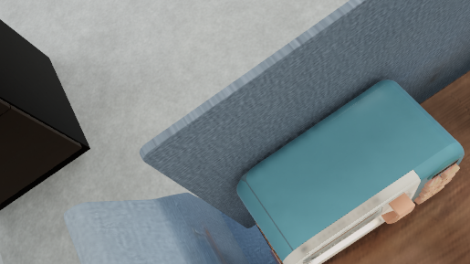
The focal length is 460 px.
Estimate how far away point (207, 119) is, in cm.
38.7
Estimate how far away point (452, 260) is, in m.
0.54
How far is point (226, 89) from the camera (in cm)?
37.8
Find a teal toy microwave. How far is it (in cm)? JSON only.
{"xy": [377, 138], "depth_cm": 48.0}
